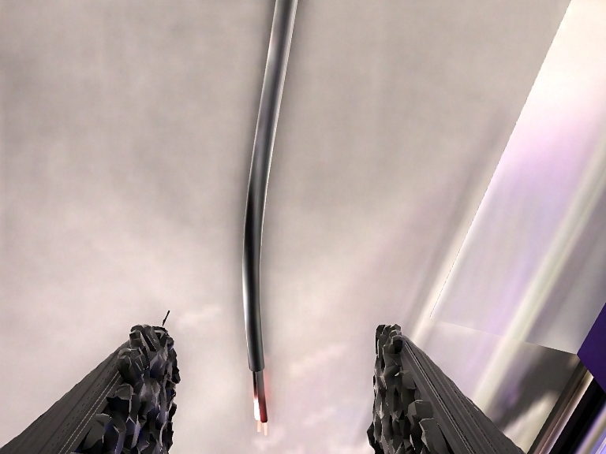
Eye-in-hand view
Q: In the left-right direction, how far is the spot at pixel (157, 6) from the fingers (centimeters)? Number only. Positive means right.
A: -1.8
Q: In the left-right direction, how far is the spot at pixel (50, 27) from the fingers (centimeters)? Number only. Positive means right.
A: -3.6
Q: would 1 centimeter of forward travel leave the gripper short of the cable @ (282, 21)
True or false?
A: true
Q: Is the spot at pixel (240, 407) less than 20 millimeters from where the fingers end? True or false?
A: false
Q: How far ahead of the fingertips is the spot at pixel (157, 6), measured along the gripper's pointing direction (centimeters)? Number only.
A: 3.2
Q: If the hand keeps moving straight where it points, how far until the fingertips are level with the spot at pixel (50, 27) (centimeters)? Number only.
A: 3.1
